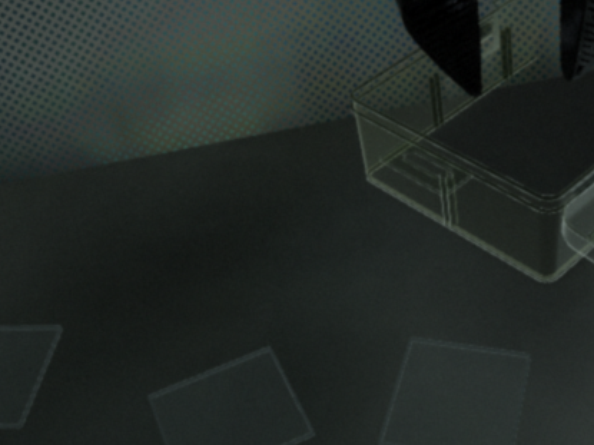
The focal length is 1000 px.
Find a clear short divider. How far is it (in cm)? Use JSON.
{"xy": [470, 391], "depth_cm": 37.3}
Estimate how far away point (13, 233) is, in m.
0.472
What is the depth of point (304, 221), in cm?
45.8
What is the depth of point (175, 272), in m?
0.441
